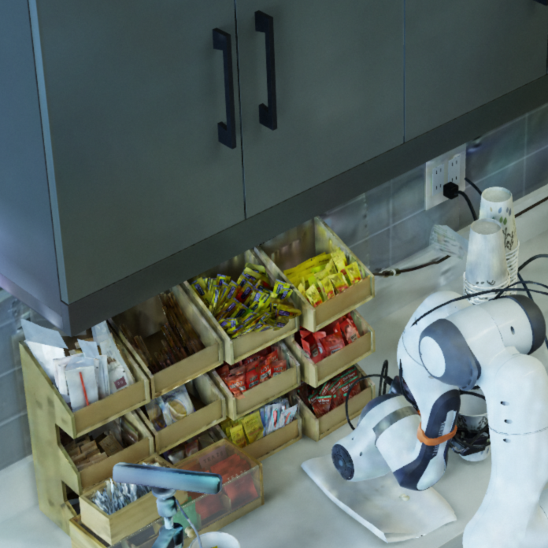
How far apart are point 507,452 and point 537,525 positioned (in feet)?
0.439

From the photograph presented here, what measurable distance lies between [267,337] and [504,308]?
0.615 m

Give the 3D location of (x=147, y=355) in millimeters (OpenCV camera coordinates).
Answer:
(-227, 146, 3687)

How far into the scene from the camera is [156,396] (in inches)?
144.40

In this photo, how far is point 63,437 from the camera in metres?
3.711

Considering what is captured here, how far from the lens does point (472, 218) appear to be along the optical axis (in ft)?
14.429

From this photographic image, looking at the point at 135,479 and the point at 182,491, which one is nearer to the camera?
the point at 135,479

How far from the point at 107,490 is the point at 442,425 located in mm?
611

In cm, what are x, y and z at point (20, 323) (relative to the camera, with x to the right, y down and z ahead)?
(-44.8, 8.9, 364.0)

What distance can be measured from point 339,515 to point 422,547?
17.5 centimetres

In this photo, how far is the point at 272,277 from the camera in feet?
12.553

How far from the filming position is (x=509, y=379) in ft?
10.605

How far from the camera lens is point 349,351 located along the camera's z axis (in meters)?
3.930

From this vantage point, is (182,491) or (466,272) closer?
(182,491)

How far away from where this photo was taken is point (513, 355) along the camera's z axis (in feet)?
10.728

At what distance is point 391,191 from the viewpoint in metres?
4.179

